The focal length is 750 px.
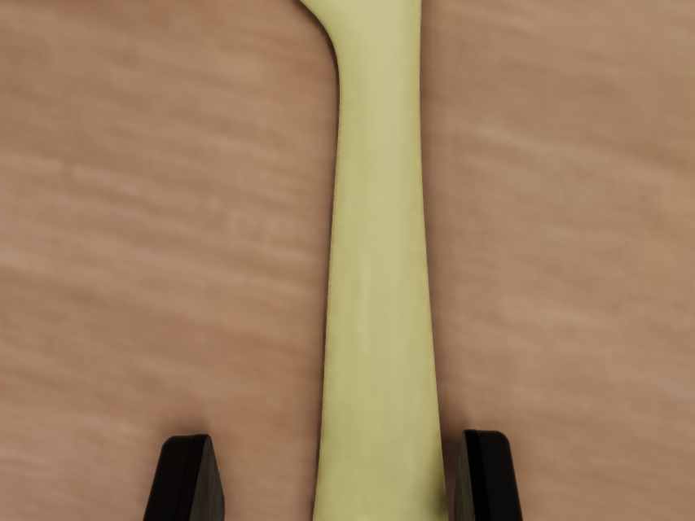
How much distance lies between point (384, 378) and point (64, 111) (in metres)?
0.06

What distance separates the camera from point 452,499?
0.12 meters

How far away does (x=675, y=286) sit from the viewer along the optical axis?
0.376 feet

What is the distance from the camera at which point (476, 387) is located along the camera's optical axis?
120mm

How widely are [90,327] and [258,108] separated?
4.4 cm

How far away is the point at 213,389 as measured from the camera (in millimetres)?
122

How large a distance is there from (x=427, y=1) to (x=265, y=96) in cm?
2.8

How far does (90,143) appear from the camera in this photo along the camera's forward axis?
0.12 meters

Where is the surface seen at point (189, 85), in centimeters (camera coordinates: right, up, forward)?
(-2.4, 2.6, 11.3)

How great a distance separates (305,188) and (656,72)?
0.180ft

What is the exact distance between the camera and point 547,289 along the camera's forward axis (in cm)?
11.6

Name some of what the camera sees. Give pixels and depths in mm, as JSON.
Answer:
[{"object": "pale yellow knife", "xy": [364, 435], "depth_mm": 114}]

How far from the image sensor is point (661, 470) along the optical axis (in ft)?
0.40

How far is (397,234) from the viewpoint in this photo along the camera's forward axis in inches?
4.30

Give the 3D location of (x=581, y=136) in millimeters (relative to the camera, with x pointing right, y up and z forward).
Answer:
(35, 19, 111)
